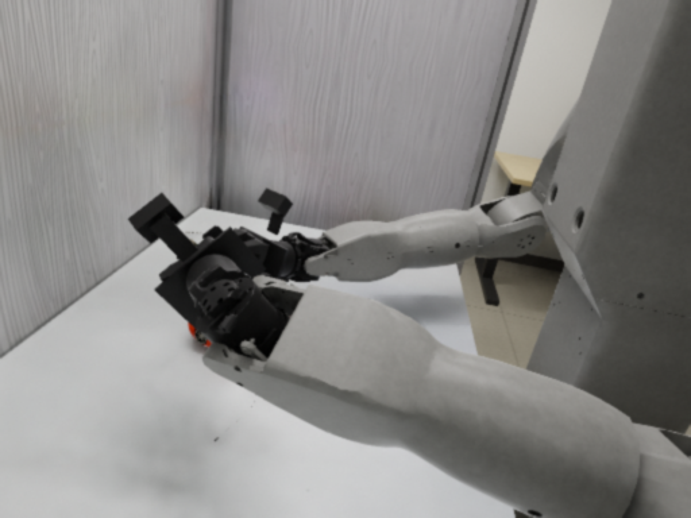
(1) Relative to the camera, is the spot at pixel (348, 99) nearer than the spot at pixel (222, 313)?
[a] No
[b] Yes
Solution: a
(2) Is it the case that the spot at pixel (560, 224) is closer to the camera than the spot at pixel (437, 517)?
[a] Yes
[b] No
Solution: b
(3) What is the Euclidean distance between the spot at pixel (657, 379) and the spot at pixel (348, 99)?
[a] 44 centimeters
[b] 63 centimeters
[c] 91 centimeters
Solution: c
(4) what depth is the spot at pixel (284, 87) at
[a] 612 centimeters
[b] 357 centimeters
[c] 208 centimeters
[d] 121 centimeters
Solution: d
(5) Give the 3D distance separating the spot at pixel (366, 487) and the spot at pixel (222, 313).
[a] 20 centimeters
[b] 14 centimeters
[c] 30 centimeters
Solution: c
